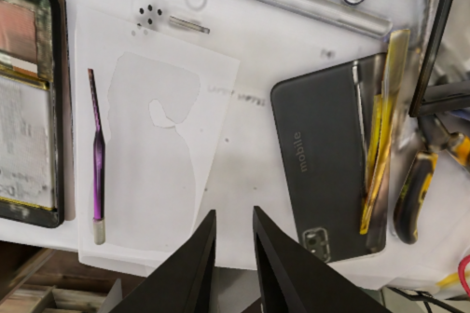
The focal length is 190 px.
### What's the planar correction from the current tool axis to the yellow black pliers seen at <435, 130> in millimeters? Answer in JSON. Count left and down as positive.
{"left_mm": -134, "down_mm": -41}

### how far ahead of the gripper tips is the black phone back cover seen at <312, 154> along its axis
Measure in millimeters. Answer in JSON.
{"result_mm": 36}

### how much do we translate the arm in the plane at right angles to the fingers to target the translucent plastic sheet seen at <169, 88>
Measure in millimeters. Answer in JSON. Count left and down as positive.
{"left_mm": 37, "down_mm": -67}

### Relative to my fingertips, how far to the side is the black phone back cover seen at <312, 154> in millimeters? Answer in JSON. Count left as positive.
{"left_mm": -57}

